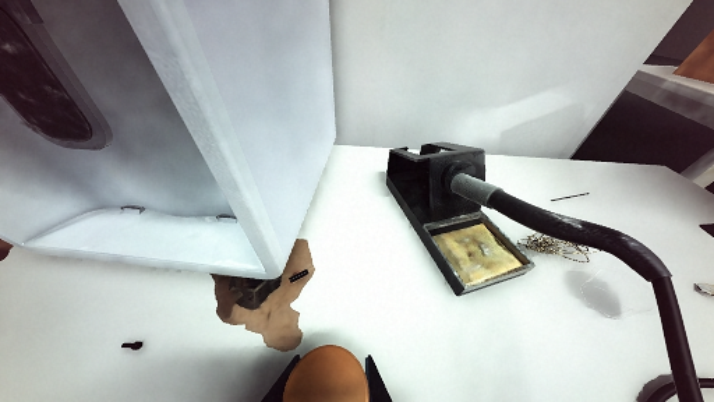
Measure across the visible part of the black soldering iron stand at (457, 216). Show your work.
True size: about 16.6 cm
Opposite edges: (425, 143), (488, 286)
Size in pixels = sqrt((488 - 425)^2 + (286 - 143)^2) = 156 px
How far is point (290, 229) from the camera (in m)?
0.177
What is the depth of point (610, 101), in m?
0.273
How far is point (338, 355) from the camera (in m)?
0.091
